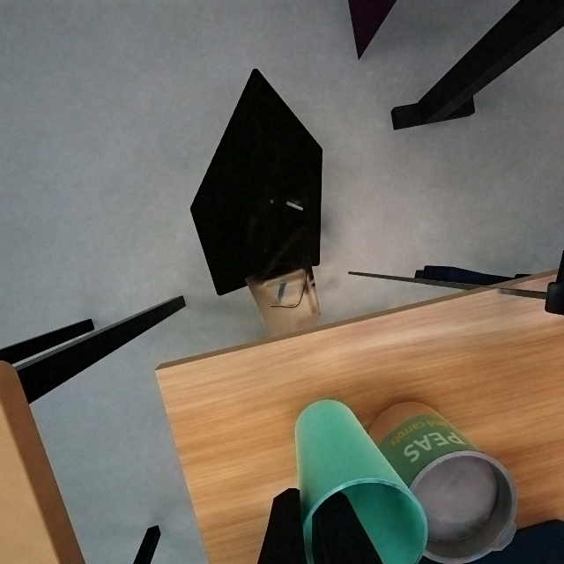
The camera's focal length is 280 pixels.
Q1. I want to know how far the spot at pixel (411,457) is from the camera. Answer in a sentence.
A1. The scene depth at the spot at pixel (411,457) is 0.160 metres.

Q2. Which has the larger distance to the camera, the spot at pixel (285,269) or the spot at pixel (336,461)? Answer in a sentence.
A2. Ranking the spot at pixel (285,269) and the spot at pixel (336,461) by depth, the farther comes out as the spot at pixel (285,269).

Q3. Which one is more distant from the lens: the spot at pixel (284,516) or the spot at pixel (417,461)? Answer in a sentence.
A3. Of the pair the spot at pixel (284,516) and the spot at pixel (417,461), the one farther out is the spot at pixel (417,461).

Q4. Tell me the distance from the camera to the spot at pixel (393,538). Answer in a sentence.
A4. The z-distance from the camera to the spot at pixel (393,538) is 0.120 metres.

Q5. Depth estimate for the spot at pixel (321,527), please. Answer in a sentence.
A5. The camera sees the spot at pixel (321,527) at a depth of 0.098 metres.

